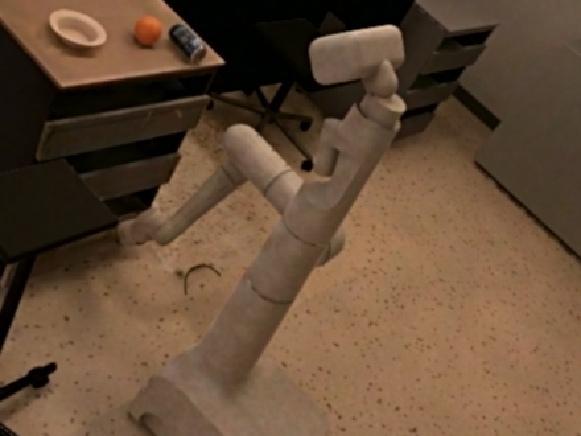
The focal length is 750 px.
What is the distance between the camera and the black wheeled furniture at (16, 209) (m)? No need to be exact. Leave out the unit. 1.3
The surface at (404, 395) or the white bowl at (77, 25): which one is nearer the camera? white bowl at (77, 25)
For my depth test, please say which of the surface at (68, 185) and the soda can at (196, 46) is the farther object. soda can at (196, 46)
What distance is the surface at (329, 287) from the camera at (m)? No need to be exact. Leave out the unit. 3.2
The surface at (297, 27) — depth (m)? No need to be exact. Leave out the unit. 3.6
